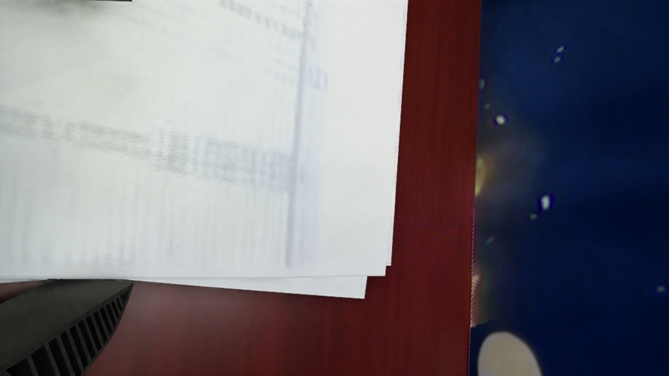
Compared with the white form at (328, 285), is the point at (196, 330) closer to the camera? (Y/N) Y
Which object lies further away from the lens, the point at (620, 211) or the point at (467, 160)? Reply in plain English. The point at (467, 160) is further away.
How much farther into the scene does the point at (644, 157) lie than the point at (247, 276)? Reply in plain English. That's about 79 millimeters.
Distance of the point at (545, 6) from the lens? Reply in plain English. Looks like 340 millimeters.
The point at (410, 347) is how far from the camera? Reply in plain English. Somewhere near 294 millimeters.
